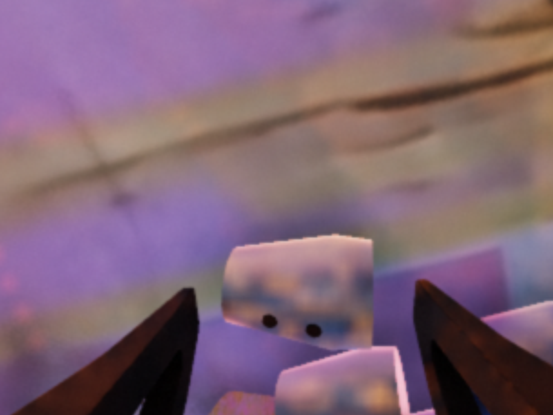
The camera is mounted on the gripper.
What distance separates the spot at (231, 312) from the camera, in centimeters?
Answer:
The distance between the lens and the spot at (231, 312) is 11.9 centimeters.
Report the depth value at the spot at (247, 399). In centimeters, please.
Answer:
The camera is separated from the spot at (247, 399) by 16.2 centimeters.
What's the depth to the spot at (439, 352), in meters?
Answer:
In camera coordinates, the spot at (439, 352) has a depth of 0.102 meters.
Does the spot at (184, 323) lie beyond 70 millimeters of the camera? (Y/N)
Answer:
Y.
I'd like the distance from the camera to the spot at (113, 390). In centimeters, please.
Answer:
The estimated depth of the spot at (113, 390) from the camera is 7.5 centimeters.
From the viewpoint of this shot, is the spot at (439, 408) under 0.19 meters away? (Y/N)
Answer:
Y.
